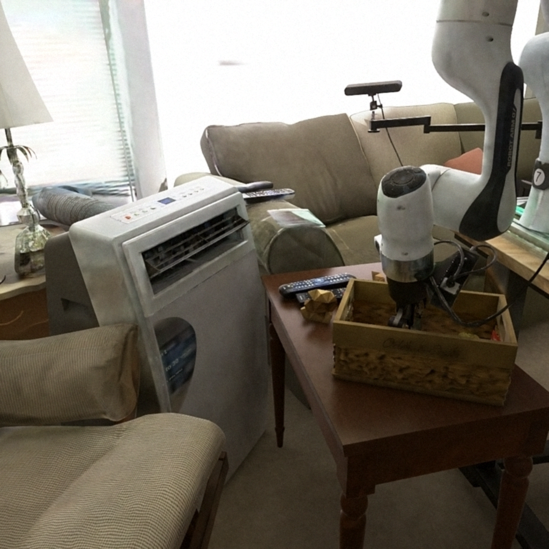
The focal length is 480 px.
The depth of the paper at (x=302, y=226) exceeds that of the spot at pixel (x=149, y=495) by 0.6 m.
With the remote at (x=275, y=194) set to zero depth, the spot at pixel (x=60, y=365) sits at -0.6 m.
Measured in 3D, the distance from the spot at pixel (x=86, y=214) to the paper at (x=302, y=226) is 0.8 m.
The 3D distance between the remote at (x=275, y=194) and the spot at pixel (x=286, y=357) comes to 0.6 m.
